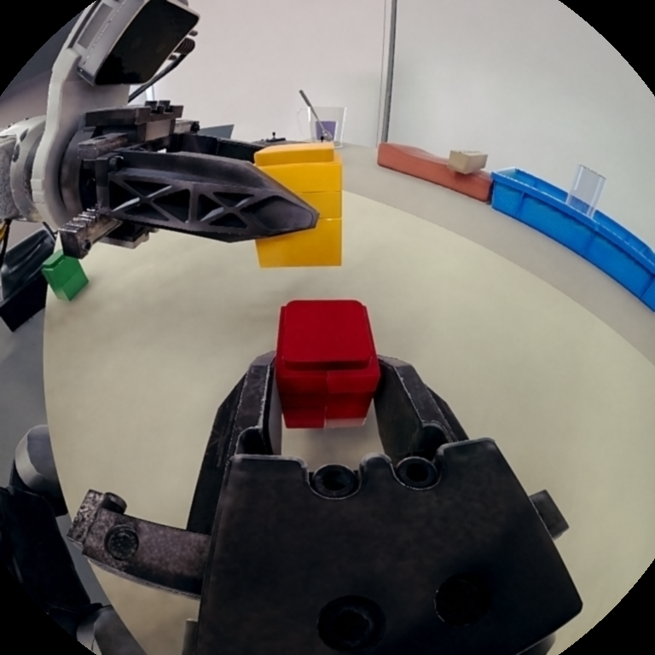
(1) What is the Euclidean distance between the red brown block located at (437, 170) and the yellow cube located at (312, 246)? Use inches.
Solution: Around 17.2 inches.
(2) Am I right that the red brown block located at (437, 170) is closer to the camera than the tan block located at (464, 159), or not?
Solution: Nope.
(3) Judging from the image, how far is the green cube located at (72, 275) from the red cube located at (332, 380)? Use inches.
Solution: Around 10.9 inches.
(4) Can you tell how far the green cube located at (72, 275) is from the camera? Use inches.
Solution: Around 7.2 inches.
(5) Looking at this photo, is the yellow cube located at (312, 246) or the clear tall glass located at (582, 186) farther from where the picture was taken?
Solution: The clear tall glass.
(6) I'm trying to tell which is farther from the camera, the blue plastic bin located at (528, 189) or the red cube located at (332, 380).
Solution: The blue plastic bin.
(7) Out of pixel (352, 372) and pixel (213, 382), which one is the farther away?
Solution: Pixel (213, 382).
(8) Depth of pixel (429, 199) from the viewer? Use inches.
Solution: Around 13.8 inches.
